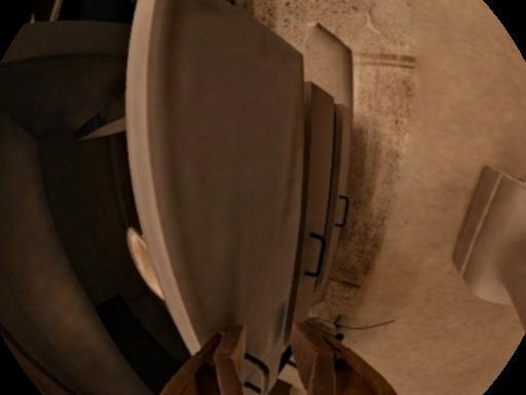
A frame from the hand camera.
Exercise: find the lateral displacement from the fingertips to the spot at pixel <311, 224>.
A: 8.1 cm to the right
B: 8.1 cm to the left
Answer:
A
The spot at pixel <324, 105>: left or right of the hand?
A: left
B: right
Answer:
B
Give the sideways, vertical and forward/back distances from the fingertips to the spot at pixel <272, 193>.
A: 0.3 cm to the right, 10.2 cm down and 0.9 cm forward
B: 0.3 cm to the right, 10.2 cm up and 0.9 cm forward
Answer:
B
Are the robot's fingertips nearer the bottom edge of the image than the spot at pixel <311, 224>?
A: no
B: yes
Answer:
B
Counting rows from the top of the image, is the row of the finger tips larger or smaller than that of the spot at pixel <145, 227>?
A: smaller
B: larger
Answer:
B
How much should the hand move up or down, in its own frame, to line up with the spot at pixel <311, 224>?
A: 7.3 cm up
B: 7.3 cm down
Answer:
A
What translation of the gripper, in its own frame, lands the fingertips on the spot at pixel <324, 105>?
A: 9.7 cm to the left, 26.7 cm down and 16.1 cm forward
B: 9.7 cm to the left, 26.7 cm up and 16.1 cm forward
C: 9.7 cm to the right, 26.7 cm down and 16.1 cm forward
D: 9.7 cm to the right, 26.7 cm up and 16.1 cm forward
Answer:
D
